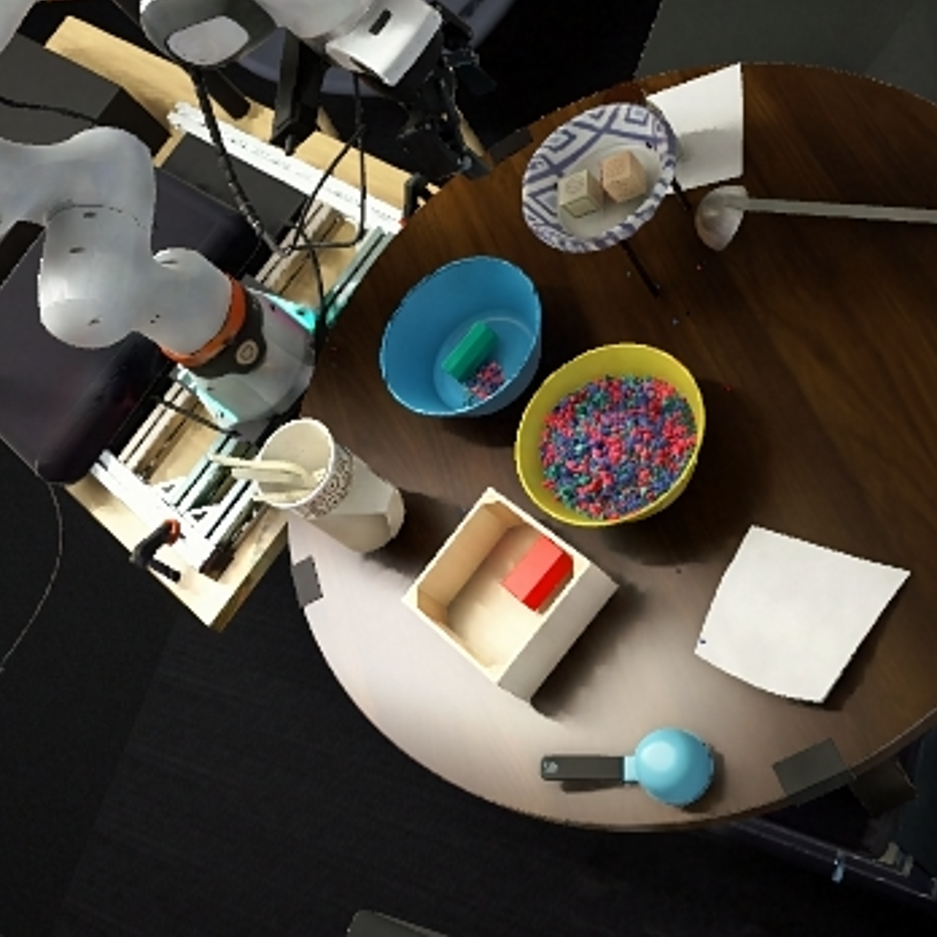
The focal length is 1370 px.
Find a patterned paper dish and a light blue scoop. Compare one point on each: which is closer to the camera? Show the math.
Patterned paper dish: at (542, 208), depth ≈ 129.5 cm
Light blue scoop: at (652, 766), depth ≈ 109.1 cm
Comparison: 109.1 < 129.5
Closer to the camera: light blue scoop
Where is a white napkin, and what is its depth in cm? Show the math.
Location: (787, 609)
Edge pixels: (769, 691), (826, 549)
Apparent span = √((826 - 769)² + (691 - 549)²) = 153 px
Real span ≈ 12.7 cm
Depth = focal length × real span / apparent span = 1370 × 12.7 / 153 = 113.7 cm
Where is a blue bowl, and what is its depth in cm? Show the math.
Location: (488, 289)
Edge pixels: (385, 335), (541, 335)
Apparent span = 541 - 385 = 156 px
Real span ≈ 15.8 cm
Depth = focal length × real span / apparent span = 1370 × 15.8 / 156 = 138.8 cm
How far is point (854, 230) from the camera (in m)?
1.240
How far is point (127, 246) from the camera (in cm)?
141.3
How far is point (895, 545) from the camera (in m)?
1.097
